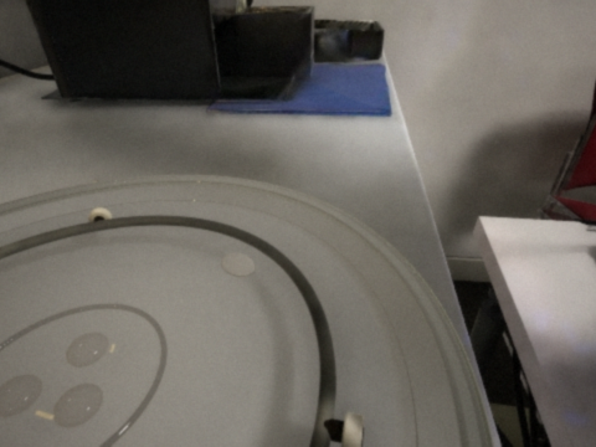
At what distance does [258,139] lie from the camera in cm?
32.4

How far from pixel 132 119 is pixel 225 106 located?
9.6cm

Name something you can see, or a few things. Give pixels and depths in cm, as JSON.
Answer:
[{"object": "turntable roller ring", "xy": [339, 432], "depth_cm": 9.4}, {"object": "blue mat", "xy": [342, 85], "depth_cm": 45.9}]

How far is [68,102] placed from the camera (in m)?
0.45

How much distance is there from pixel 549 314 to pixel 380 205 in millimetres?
231

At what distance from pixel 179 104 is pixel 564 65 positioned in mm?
1084

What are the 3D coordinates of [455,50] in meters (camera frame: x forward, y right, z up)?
(1.002, 0.445, 0.488)

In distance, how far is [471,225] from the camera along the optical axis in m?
1.30

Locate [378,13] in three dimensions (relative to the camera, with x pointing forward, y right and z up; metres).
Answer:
(0.982, 0.221, 0.576)

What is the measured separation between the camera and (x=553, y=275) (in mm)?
369

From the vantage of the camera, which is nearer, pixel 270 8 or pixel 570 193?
pixel 270 8

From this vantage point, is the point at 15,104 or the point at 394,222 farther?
the point at 15,104

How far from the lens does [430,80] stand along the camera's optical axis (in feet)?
3.46

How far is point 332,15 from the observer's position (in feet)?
3.29

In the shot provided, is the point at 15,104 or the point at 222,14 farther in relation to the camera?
the point at 15,104

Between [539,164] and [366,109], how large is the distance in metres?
1.05

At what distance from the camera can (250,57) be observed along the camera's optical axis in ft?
1.58

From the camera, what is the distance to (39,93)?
491mm
